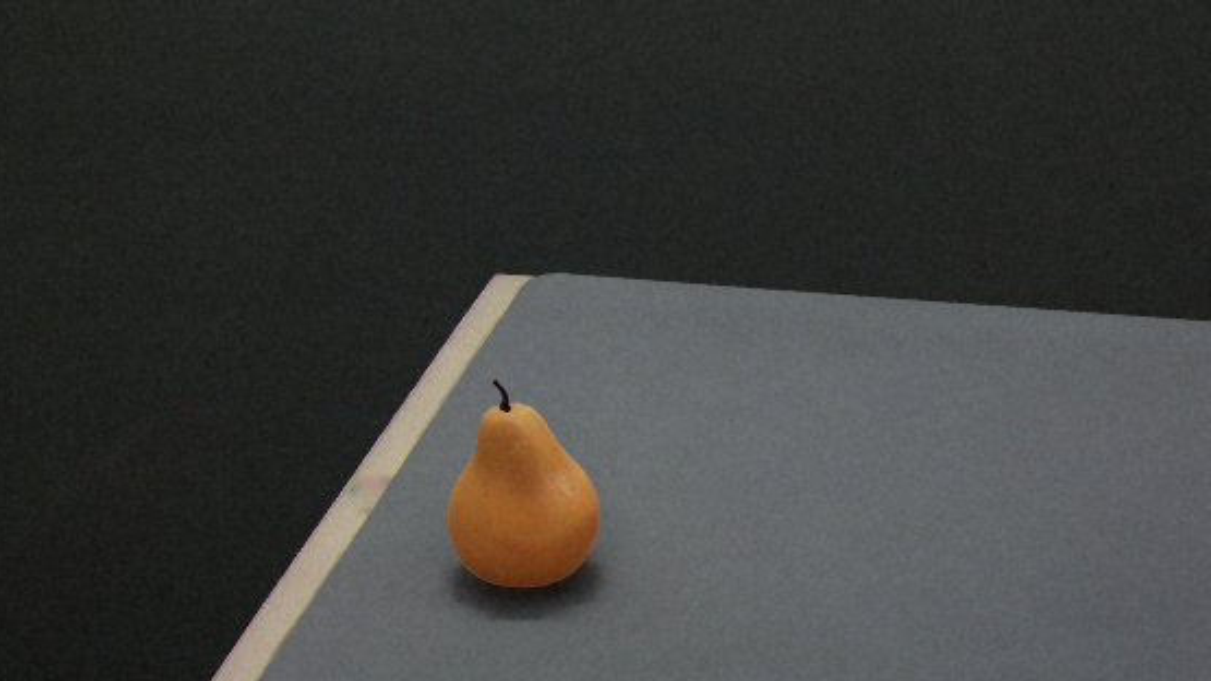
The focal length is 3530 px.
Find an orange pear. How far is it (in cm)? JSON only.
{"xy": [513, 518], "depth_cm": 164.9}
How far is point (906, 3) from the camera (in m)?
2.580
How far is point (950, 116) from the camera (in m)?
2.610
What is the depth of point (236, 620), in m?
2.970
